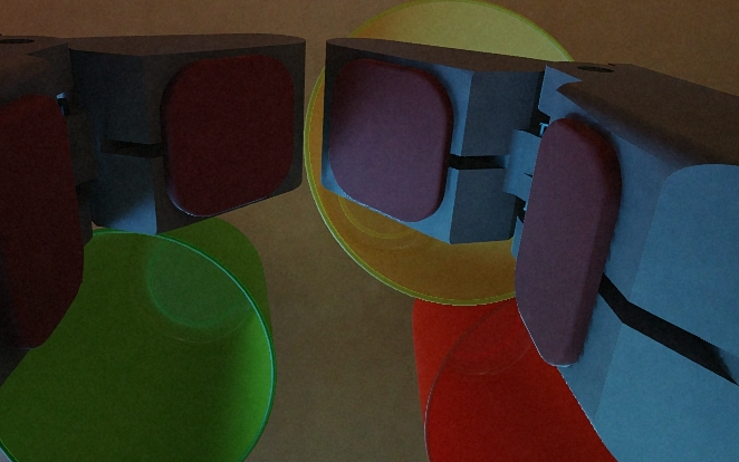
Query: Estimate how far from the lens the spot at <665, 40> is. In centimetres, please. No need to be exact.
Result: around 22 centimetres
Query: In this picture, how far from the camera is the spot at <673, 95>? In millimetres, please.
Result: around 76 millimetres
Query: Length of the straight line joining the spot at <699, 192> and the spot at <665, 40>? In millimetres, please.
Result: around 208 millimetres
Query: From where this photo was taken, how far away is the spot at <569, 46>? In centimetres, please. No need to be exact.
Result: around 22 centimetres
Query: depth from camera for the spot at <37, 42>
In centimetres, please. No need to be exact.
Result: around 8 centimetres
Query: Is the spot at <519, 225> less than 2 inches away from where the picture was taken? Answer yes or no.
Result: no
